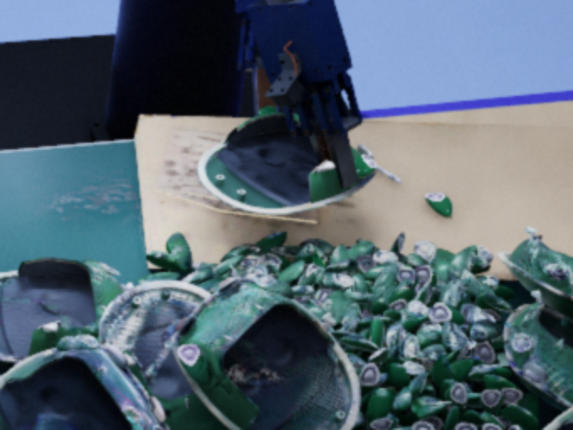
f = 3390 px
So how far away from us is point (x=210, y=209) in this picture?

11.3 feet

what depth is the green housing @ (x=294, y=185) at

11.0 feet

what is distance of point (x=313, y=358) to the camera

10.3 feet

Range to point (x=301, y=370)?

10.2 feet

